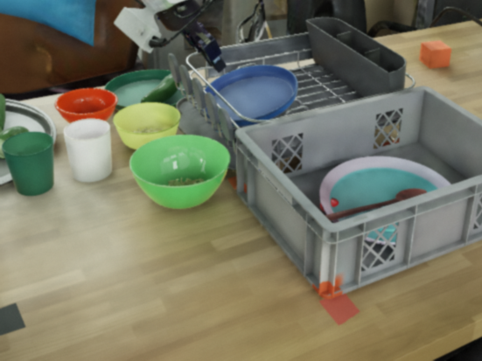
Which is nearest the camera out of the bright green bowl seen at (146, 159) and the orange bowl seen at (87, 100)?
I'd say the bright green bowl.
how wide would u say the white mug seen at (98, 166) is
My estimate is 6.7 cm.
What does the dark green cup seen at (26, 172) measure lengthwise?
Somewhere around 10.4 cm.
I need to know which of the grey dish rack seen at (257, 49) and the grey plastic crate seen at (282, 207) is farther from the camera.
The grey dish rack is the more distant one.
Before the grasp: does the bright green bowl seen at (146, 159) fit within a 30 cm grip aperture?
Yes
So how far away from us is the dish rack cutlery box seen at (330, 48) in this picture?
139.8 cm from the camera.
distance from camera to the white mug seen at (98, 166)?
Roughly 112.4 cm from the viewpoint.
